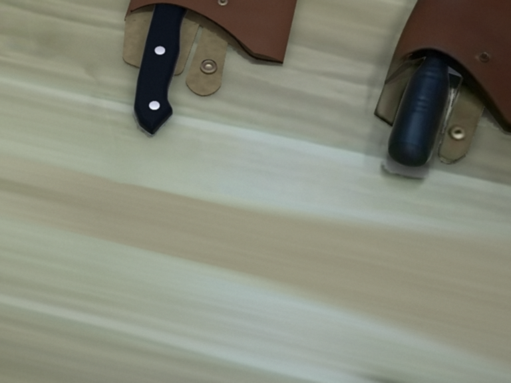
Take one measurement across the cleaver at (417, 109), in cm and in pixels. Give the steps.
Physical size: about 3.2 cm
Opposite edges: (400, 103), (442, 119)
Apparent size = sqrt((442 - 400)^2 + (119 - 103)^2) = 45 px
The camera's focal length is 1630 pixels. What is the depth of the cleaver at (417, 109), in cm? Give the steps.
Depth = focal length * physical size / apparent size = 1630 * 3.2 / 45 = 115.9 cm
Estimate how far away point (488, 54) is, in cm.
117.1
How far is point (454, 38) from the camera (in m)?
1.173
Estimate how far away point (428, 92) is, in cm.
114.2
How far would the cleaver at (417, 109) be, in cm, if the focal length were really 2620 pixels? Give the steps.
Depth = focal length * physical size / apparent size = 2620 * 3.2 / 45 = 186.3 cm
